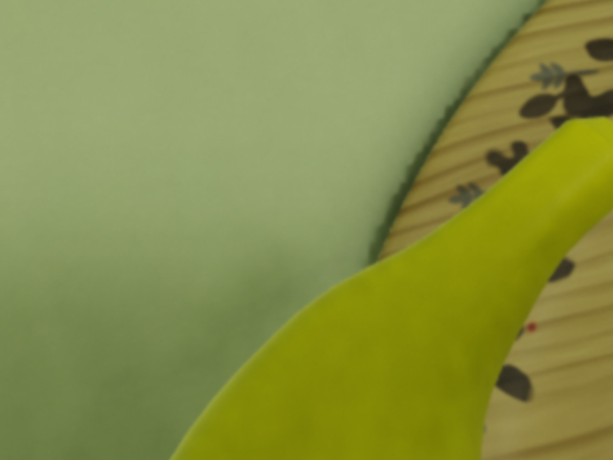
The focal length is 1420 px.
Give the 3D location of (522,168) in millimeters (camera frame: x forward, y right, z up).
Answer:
(135, 21, 6)

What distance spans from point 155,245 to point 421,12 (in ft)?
0.238

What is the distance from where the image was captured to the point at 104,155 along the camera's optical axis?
0.291m

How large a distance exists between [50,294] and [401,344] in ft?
0.564

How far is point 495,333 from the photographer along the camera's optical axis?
130mm

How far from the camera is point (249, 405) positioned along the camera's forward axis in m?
0.123

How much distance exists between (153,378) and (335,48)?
0.252 ft

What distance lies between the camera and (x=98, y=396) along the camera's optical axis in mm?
281

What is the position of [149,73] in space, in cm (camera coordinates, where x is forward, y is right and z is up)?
(29.3, -3.2, 3.2)

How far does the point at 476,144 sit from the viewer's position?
0.273 meters

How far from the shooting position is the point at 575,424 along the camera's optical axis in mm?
267

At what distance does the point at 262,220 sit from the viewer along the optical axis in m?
0.286

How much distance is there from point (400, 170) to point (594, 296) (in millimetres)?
47

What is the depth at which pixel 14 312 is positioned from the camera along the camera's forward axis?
285mm

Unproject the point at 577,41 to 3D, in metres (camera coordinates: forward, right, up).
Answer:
(0.276, 0.053, 0.037)

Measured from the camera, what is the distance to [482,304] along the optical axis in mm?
129
